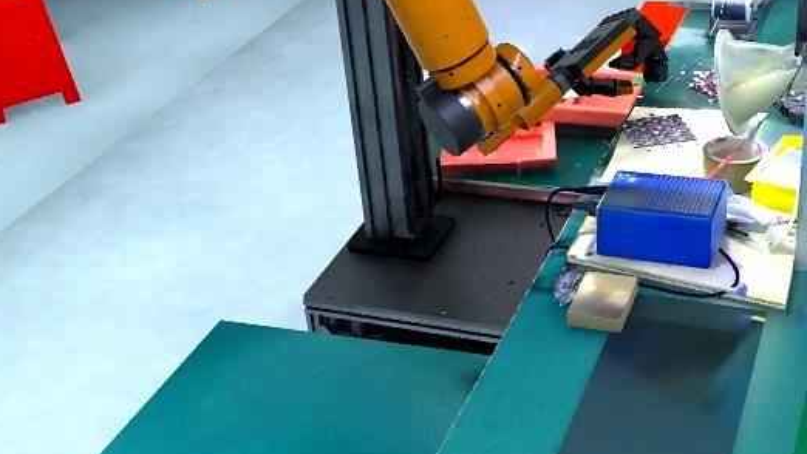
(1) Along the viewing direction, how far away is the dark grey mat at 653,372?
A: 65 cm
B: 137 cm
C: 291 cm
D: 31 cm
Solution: B
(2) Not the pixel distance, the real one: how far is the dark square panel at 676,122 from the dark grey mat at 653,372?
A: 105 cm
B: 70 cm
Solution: B
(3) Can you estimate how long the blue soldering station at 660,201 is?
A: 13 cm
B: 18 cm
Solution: B
